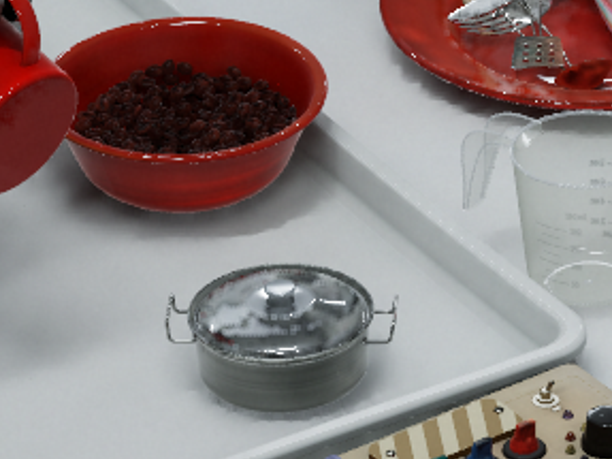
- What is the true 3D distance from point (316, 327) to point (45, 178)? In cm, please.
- ~29 centimeters
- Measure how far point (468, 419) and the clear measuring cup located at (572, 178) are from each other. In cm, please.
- Roughly 23 centimeters.
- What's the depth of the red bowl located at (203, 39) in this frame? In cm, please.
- It's 334 centimeters away.
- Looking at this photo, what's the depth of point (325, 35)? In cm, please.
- Approximately 344 centimeters.
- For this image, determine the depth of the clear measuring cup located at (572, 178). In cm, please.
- The depth is 320 centimeters.
